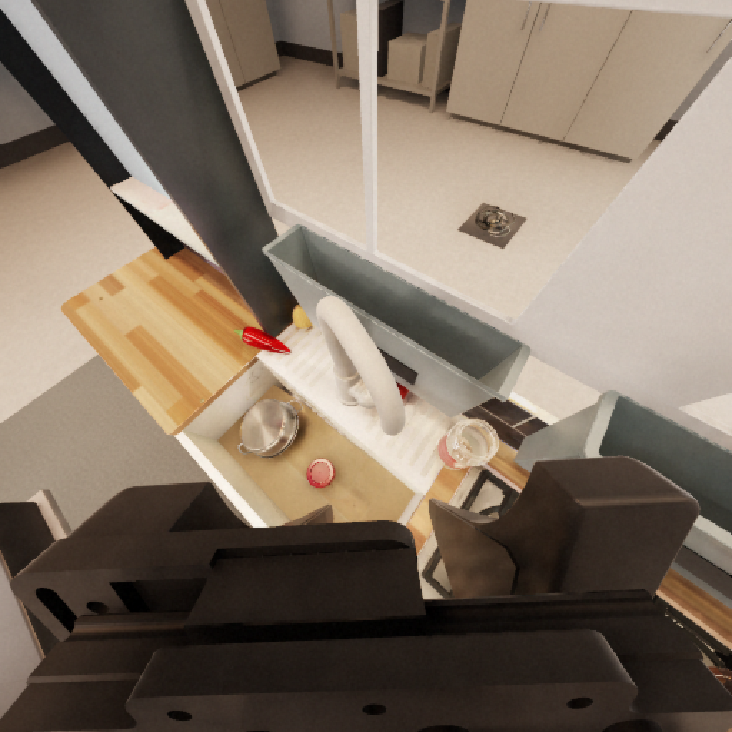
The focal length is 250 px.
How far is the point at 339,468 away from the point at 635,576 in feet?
1.302

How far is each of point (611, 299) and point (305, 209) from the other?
65.98 inches

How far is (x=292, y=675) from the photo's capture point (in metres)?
0.024

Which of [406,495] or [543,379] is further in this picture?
[543,379]

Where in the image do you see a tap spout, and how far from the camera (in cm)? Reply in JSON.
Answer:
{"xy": [333, 318], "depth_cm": 15.4}

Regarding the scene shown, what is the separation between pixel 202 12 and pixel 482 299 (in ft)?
3.733

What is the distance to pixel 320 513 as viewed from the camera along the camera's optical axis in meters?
0.121

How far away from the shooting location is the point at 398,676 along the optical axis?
0.078 feet

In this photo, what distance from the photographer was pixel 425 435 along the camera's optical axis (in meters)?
0.334

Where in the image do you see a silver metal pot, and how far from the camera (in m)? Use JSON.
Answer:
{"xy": [279, 421], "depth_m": 0.398}

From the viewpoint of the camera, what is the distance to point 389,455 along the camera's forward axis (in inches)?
12.76

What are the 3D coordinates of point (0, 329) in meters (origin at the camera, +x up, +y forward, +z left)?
(0.168, 1.137, 1.686)

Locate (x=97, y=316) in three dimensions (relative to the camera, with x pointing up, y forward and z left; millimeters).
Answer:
(90, 451, 491)

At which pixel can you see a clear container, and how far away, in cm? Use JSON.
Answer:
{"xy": [473, 438], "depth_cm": 29.2}

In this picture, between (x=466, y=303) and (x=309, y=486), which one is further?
(x=309, y=486)

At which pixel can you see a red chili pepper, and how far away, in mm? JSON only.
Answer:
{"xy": [253, 333], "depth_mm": 385}

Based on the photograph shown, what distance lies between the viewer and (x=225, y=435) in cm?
44.5

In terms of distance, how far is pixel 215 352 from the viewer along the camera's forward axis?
1.334 ft

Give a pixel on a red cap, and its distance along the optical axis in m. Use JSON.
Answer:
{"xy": [325, 473], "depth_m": 0.391}

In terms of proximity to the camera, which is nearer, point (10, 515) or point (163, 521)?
point (163, 521)

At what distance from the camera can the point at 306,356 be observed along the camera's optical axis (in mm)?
395

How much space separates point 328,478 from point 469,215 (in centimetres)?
155.8
